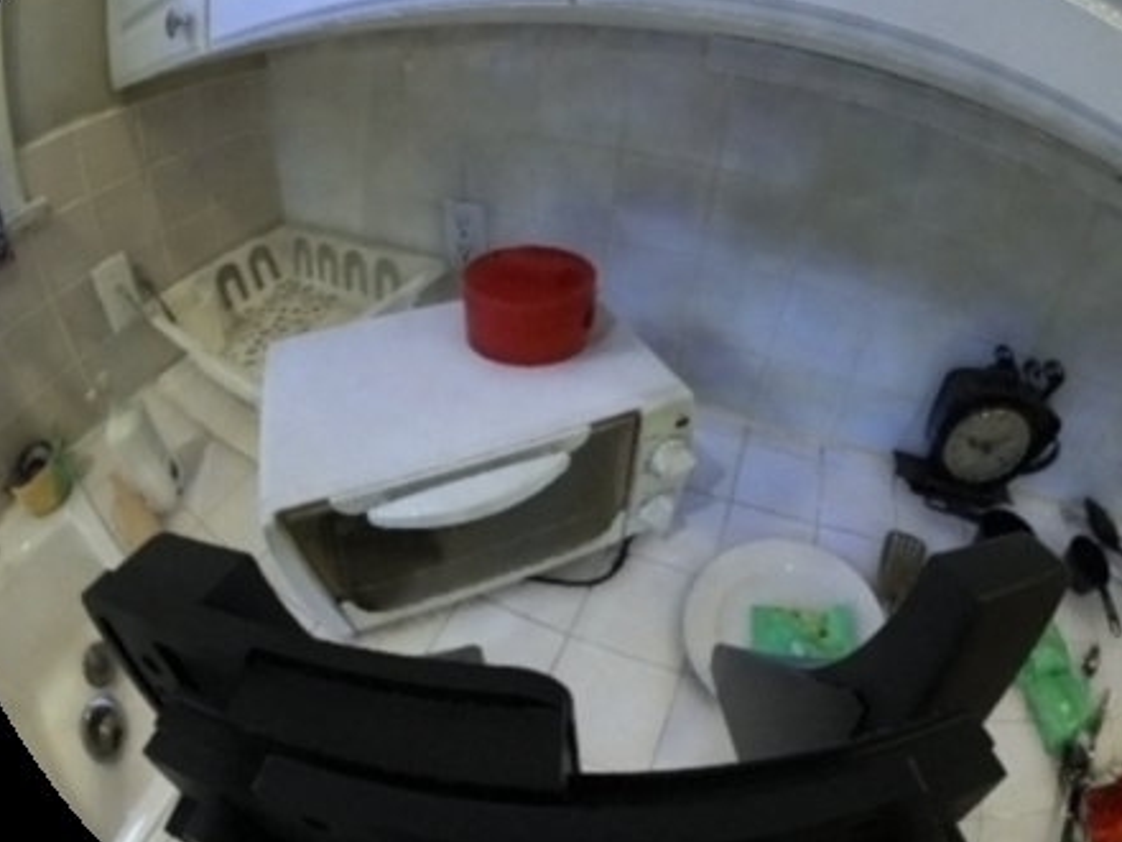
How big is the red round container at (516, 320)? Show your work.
Actual size ≈ 10.8 cm
Edge pixels: (464, 306), (594, 306)
Apparent size = 594 − 464 = 130 px
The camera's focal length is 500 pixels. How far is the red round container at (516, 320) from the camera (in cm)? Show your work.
Depth = focal length × actual size / apparent size = 500 × 10.8 / 130 = 41.5 cm
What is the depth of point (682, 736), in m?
0.338
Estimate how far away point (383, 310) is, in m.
0.583
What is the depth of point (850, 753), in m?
0.031
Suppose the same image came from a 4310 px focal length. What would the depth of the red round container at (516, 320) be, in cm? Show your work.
Depth = focal length × actual size / apparent size = 4310 × 10.8 / 130 = 358.1 cm
